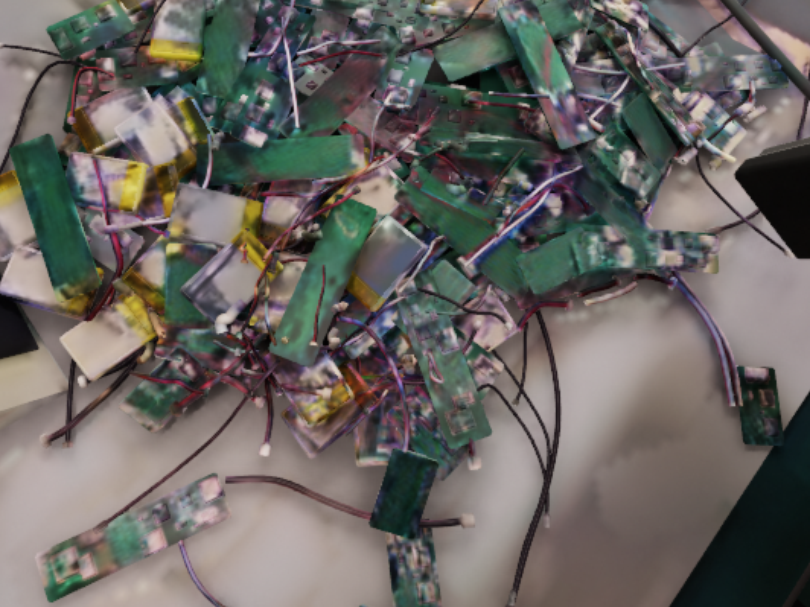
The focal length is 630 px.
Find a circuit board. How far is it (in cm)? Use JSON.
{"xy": [640, 78], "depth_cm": 28.1}
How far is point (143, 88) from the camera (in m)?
0.263
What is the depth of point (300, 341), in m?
0.229
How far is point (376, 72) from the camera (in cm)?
26.6
